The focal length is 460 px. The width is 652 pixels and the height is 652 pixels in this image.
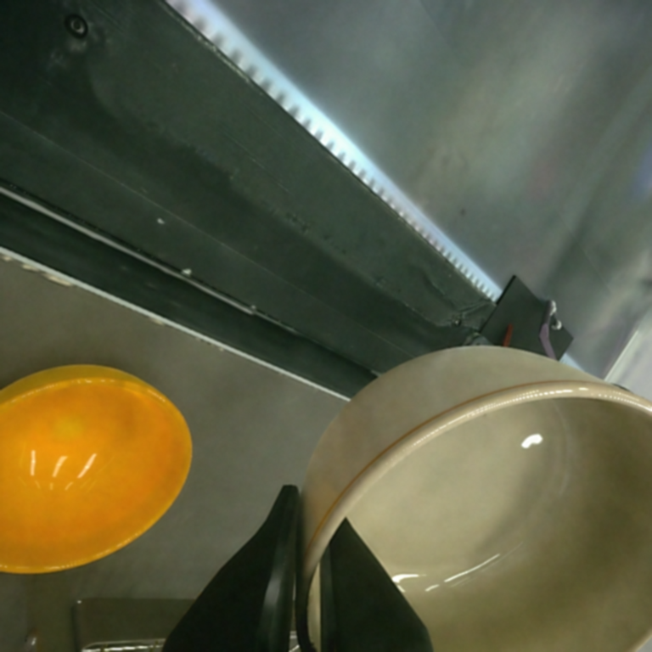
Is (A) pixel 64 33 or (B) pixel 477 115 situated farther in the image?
(B) pixel 477 115

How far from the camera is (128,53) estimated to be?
0.716 feet

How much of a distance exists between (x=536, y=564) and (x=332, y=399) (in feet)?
0.68

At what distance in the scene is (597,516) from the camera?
19.6cm

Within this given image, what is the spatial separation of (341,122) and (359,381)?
0.721 feet

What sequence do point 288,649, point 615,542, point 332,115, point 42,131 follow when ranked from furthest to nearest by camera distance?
point 332,115 → point 42,131 → point 615,542 → point 288,649

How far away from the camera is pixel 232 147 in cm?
26.1

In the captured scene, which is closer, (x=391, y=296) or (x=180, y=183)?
(x=180, y=183)

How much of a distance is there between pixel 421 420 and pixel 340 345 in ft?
0.80

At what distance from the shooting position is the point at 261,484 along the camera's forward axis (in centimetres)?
38.2

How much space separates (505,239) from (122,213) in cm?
33.3

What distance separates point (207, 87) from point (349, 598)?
241 millimetres

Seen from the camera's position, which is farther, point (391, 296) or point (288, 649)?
point (391, 296)

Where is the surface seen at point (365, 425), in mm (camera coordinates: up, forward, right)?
(-31, 143, 12)

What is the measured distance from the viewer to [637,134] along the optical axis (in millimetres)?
483

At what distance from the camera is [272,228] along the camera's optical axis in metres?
0.30

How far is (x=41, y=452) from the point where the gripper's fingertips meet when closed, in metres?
0.17

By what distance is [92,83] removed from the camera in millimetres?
216

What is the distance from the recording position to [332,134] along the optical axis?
11.56 inches

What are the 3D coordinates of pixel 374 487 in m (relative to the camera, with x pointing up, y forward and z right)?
(-0.069, 0.197, 0.021)

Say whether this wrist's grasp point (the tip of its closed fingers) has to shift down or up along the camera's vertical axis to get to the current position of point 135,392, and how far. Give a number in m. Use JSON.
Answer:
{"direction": "up", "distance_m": 0.036}

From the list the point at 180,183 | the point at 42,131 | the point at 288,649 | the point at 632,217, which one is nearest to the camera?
the point at 288,649

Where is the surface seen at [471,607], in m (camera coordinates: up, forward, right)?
(-0.128, 0.209, 0.066)

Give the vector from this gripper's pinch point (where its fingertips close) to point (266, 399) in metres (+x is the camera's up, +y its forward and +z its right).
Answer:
(0.015, 0.170, -0.038)

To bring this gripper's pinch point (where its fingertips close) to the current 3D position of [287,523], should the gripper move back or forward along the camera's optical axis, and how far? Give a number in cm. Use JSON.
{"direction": "back", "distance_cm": 3.4}

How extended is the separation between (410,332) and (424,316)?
0.064 ft

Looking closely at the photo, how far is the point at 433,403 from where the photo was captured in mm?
131
